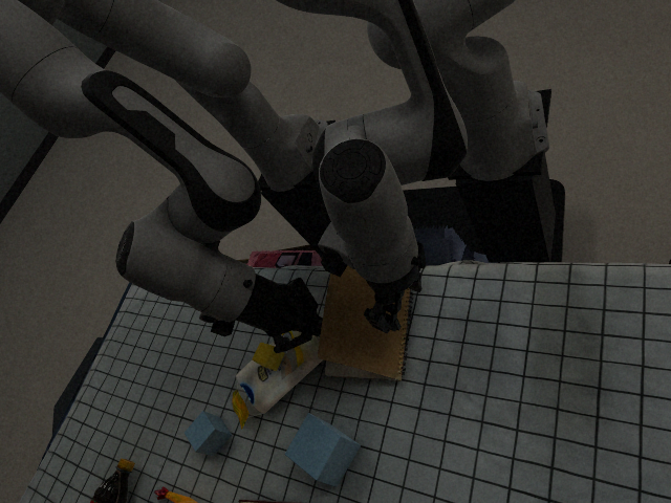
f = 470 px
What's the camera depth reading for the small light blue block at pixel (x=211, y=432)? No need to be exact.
In this image, the depth of the small light blue block at pixel (x=211, y=432) is roughly 32 inches.

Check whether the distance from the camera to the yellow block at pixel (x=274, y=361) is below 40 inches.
Yes

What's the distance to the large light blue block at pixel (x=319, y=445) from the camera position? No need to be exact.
The camera is separated from the large light blue block at pixel (x=319, y=445) by 27 inches.

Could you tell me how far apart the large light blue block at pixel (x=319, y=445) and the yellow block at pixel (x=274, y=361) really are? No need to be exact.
The large light blue block at pixel (x=319, y=445) and the yellow block at pixel (x=274, y=361) sit about 7 inches from each other.

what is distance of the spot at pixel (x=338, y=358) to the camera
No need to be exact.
The distance between the lens and the spot at pixel (x=338, y=358) is 29 inches.

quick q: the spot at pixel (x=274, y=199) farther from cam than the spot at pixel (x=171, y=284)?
Yes

